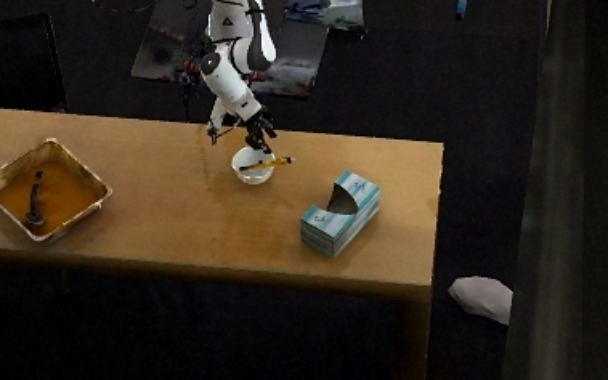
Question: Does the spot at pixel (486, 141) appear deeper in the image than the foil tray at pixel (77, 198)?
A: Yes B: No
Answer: A: Yes

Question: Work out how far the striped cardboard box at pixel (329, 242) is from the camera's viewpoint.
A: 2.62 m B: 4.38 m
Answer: B: 4.38 m

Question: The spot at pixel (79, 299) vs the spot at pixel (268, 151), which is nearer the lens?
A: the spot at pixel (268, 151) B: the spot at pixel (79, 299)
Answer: A: the spot at pixel (268, 151)

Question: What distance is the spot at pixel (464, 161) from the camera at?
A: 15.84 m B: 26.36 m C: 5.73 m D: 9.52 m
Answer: C: 5.73 m

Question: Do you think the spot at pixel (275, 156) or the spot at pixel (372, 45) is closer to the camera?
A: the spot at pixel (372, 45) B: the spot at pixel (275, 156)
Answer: B: the spot at pixel (275, 156)

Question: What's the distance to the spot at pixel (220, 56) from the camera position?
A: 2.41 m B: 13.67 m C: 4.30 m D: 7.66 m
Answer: C: 4.30 m

